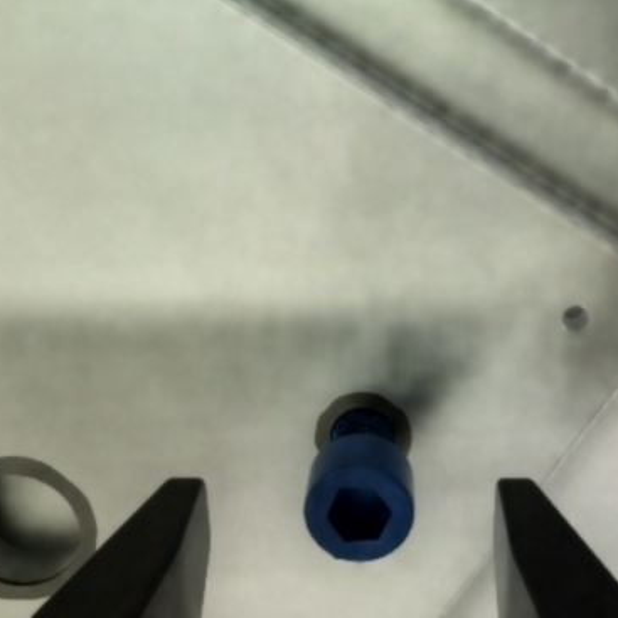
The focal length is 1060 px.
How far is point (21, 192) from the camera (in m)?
0.130
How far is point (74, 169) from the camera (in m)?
0.129
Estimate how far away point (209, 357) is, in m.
0.136
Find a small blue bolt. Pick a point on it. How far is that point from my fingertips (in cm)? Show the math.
Where the fingertips would meet: at (351, 513), depth ~ 12.4 cm
Small blue bolt: at (374, 519), depth ~ 12.6 cm
Forward = object depth - fingertip depth = 12.6 - 12.4 = 0.2 cm
Right of the fingertips ~ 0.3 cm
Down from the fingertips ~ 0.1 cm
Distance = sqrt(forward**2 + right**2 + down**2) = sqrt(0.2**2 + 0.3**2 + 0.1**2) = 0.4 cm
